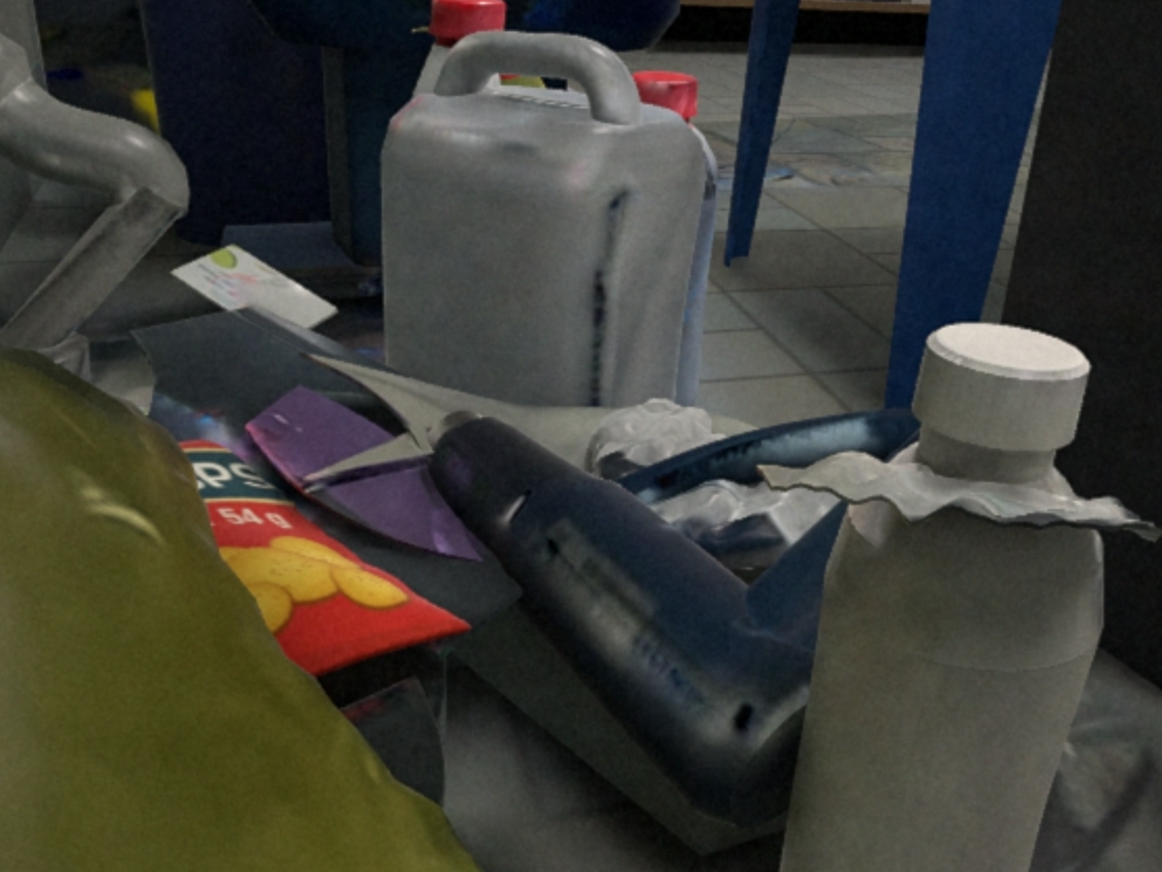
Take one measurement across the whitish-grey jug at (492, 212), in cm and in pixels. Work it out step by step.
Physical span ≈ 19.2 cm
Endpoints: (381, 196), (694, 241)
Span in the image = sqrt((694 - 381)^2 + (241 - 196)^2) = 316 px
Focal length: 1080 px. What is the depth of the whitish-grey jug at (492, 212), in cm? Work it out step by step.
Depth = focal length * physical span / span in the image = 1080 * 19.2 / 316 = 65.6 cm
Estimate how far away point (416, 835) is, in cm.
30.3
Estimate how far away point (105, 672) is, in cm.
26.5
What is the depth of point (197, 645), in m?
0.291
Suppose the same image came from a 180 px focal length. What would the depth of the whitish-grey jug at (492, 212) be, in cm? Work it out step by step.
Depth = focal length * physical span / span in the image = 180 * 19.2 / 316 = 10.9 cm
